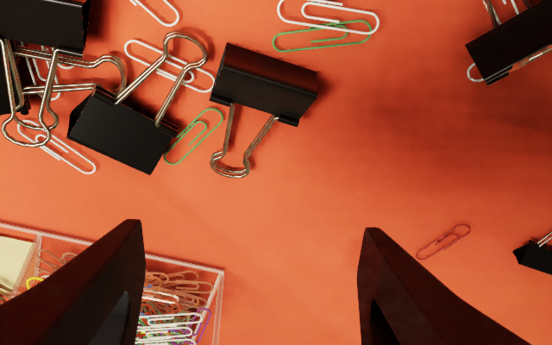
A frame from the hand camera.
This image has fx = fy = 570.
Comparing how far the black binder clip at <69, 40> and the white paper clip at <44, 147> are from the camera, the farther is the white paper clip.
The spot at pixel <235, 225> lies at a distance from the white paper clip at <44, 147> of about 0.08 metres.
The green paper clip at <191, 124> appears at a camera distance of 0.20 metres.
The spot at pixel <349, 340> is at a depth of 0.29 metres.
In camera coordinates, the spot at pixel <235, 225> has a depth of 0.24 metres.
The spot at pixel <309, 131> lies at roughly 0.20 metres from the camera.
